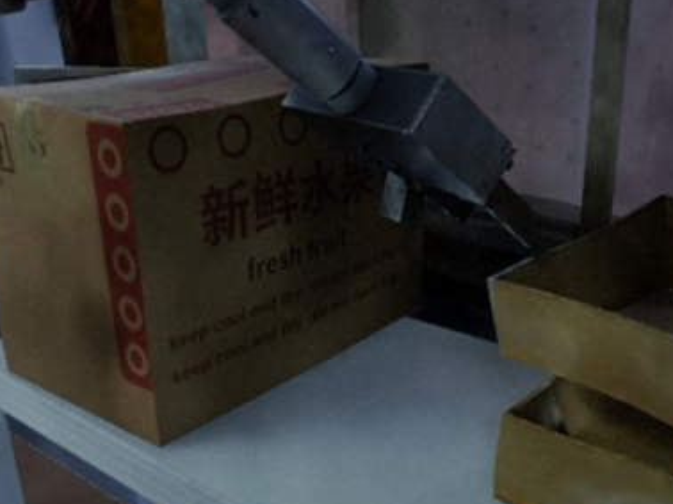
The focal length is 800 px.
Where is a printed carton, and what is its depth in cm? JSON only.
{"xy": [223, 230], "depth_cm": 74.1}
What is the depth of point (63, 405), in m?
0.830
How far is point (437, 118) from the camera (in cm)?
49.1
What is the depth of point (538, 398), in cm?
65.4
